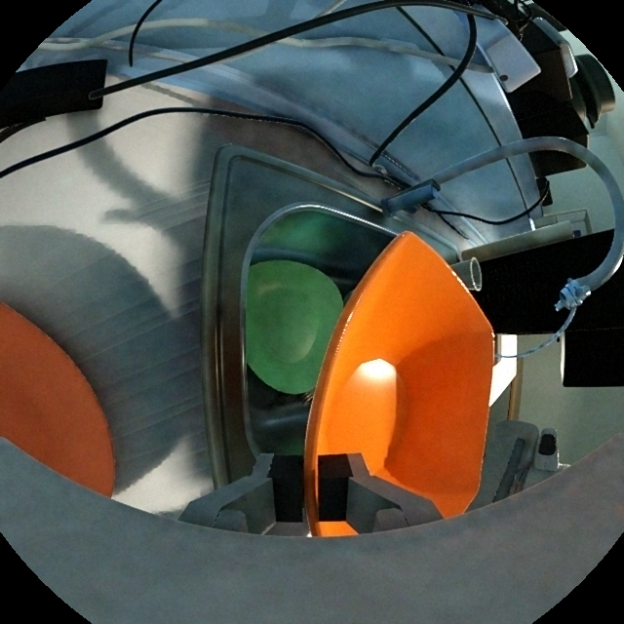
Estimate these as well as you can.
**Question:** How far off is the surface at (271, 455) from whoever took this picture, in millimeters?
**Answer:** 74

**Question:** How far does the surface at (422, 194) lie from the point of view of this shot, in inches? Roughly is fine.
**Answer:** 13

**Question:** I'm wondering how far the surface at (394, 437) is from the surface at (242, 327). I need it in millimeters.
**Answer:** 160

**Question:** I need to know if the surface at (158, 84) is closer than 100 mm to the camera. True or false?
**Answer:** false

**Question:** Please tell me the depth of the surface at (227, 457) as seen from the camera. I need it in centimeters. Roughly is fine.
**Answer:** 21

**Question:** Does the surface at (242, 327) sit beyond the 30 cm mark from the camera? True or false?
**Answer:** false

